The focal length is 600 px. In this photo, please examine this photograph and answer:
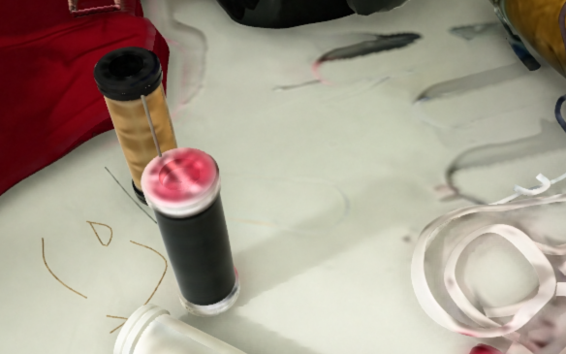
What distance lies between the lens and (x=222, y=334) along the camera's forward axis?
18.6cm

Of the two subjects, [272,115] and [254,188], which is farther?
[272,115]

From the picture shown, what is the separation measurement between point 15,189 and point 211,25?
4.61 inches

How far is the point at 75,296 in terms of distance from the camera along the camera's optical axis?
197 mm

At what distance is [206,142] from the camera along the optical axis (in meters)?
0.24

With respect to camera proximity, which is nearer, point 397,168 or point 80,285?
point 80,285

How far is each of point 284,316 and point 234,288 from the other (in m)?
0.02

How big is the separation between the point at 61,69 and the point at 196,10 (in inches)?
3.05

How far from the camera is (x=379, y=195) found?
0.714ft

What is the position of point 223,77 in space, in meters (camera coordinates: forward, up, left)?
(0.263, 0.043, 0.026)

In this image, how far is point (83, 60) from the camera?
24.6 centimetres

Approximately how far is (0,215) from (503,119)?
19.3 centimetres

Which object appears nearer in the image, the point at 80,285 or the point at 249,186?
the point at 80,285

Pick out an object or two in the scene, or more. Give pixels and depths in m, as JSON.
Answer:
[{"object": "small black thread spool", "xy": [182, 213], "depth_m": 0.148}]

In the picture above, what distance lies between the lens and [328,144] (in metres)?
0.23

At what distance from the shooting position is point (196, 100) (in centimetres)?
25.4

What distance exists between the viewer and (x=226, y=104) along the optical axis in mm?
252

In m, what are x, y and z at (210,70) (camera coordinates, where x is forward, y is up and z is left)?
(0.266, 0.047, 0.032)
